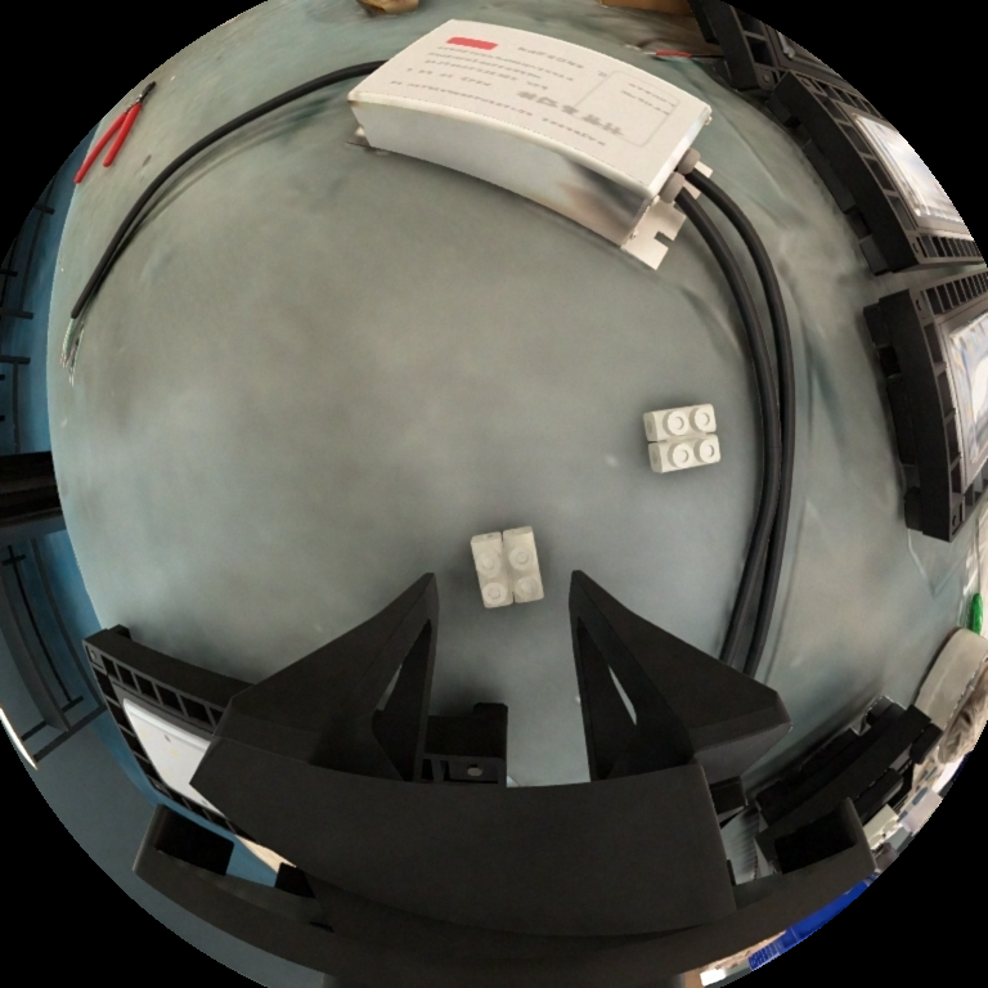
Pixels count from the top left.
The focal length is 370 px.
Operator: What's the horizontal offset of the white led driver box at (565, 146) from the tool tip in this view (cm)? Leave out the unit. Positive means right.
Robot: +1.8
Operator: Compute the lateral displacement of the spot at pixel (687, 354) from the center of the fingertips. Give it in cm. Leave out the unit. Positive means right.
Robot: +6.9
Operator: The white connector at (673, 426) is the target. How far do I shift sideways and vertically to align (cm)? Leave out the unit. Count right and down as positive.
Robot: +5.4, -4.8
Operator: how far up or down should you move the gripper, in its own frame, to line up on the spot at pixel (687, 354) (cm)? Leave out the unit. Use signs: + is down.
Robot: -7.0
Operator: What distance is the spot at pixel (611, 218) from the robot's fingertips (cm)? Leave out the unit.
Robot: 13.1
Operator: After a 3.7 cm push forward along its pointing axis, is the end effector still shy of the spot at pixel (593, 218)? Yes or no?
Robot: Yes
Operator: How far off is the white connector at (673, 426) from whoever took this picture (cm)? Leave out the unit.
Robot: 11.0
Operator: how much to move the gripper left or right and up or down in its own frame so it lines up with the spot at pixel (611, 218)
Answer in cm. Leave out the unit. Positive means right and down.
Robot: +3.7, -11.7
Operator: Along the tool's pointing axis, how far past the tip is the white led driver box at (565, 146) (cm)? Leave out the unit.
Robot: 3.0
